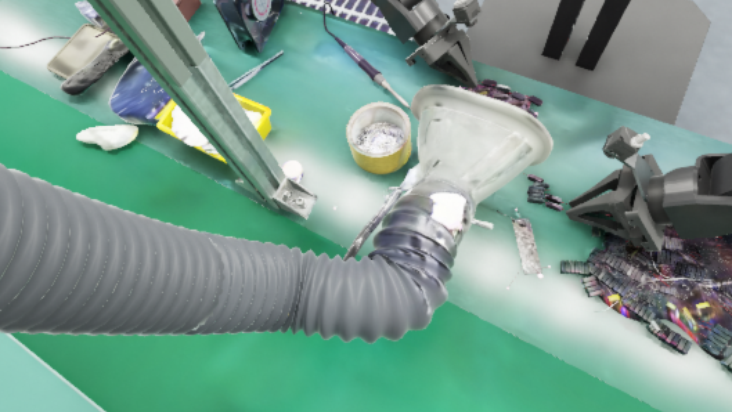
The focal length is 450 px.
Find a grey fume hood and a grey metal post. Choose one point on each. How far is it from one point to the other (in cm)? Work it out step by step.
Grey fume hood: pixel (334, 297), depth ≈ 41.3 cm
Grey metal post: pixel (204, 96), depth ≈ 44.1 cm
Difference in the image plane ≈ 22.8 cm
Depth difference = 44.1 - 41.3 = 2.8 cm
Total distance = √(difference in the image plane² + depth difference²) = √(22.8² + 2.8²) = 23.0 cm
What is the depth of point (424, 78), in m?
0.736
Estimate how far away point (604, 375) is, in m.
0.530
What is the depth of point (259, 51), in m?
0.800
